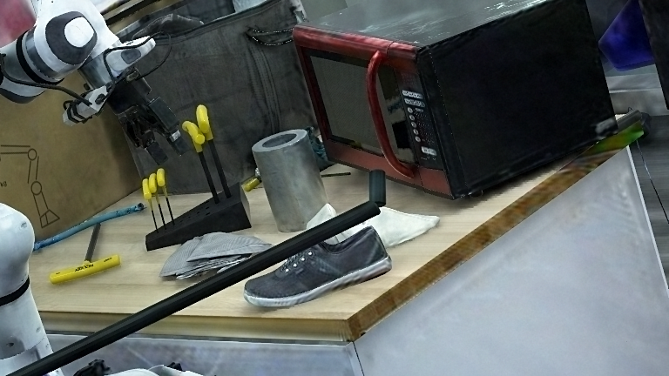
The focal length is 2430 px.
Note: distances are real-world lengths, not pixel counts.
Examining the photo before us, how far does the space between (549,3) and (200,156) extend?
708 mm

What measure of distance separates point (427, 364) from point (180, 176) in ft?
2.99

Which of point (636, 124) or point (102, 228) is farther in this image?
point (102, 228)

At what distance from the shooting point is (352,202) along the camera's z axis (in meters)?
4.26

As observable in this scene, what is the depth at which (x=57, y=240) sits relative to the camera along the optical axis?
15.004ft

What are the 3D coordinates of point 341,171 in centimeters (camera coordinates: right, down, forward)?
(1.4, -3.0, 446.0)

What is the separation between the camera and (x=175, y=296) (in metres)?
3.40

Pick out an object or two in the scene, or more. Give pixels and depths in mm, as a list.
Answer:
- microwave [497, 62]: 4014 mm
- grey cylinder [290, 178]: 4166 mm
- dark grey shoe [300, 278]: 3830 mm
- grey cloth [185, 258]: 4180 mm

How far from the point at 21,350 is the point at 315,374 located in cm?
46.2

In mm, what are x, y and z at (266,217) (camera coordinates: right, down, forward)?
(-120, 52, 4332)

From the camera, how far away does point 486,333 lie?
398.3 centimetres

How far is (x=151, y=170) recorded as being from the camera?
4.66 m

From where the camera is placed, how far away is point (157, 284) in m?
4.15

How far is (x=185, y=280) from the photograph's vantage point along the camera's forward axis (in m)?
4.12

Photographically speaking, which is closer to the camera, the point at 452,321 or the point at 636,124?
the point at 452,321

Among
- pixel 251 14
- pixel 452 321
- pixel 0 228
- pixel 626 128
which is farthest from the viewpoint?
pixel 251 14

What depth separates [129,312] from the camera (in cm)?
405.4

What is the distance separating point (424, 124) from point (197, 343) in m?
0.52
